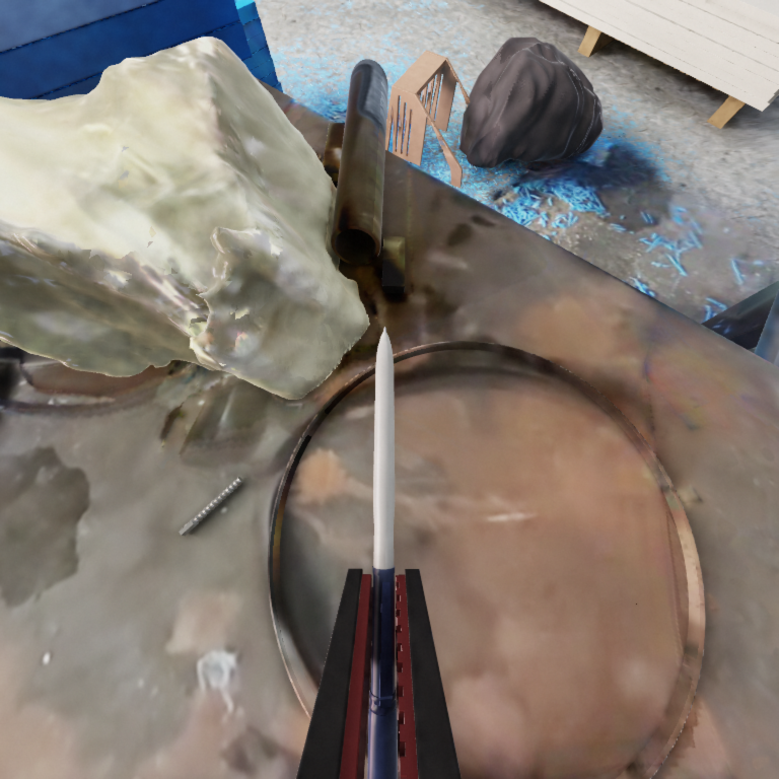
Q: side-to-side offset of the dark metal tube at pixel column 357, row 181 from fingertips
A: 0.028 metres left
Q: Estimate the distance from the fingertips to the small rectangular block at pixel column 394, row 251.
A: roughly 0.277 metres
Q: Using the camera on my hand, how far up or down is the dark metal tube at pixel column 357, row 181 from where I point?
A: 0.220 metres up
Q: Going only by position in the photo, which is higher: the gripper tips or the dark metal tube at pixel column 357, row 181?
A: the dark metal tube at pixel column 357, row 181
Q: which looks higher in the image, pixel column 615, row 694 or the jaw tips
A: the jaw tips
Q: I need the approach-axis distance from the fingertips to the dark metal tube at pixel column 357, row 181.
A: roughly 0.214 metres
